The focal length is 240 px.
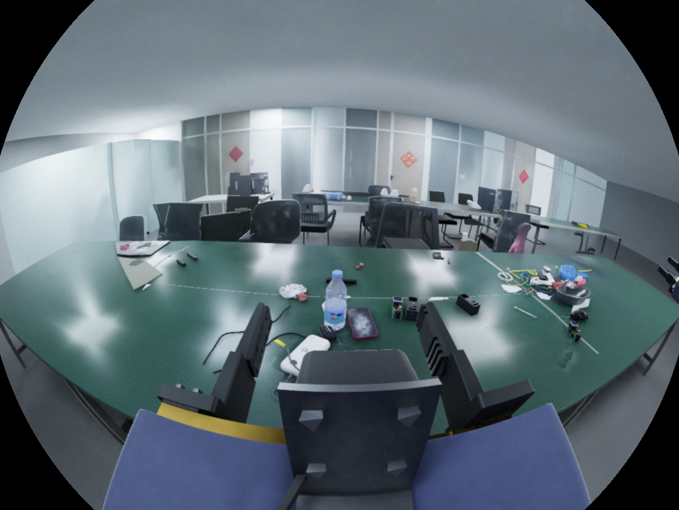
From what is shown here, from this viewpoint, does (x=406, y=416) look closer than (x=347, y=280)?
Yes

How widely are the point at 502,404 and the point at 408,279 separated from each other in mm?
1071

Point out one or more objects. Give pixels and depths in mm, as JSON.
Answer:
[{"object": "flat white sheet", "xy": [126, 250], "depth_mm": 1274}, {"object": "clear water bottle", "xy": [337, 297], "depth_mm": 702}, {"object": "grey open container", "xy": [577, 296], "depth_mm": 791}, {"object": "flat beige panel", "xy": [133, 272], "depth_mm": 1007}, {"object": "red cased phone", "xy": [357, 319], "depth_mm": 794}]

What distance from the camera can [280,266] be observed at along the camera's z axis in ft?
3.915

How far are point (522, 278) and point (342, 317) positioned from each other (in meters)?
1.098

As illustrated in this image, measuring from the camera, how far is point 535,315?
78.2 cm

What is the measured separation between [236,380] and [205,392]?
57.2 cm

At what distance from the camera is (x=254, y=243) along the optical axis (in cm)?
150.9

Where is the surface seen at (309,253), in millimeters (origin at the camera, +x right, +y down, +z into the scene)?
(-171, -9, 1373)

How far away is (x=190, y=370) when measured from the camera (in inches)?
20.84

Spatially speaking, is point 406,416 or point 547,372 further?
point 547,372

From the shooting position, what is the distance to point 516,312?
815 mm

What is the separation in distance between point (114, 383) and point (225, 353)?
37.5 centimetres

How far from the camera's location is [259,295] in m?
0.932

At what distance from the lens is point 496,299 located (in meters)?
0.915

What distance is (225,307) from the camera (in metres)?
0.830

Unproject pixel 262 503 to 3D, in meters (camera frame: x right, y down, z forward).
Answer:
(-0.018, 0.060, 0.034)

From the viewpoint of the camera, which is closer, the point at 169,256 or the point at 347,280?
the point at 347,280
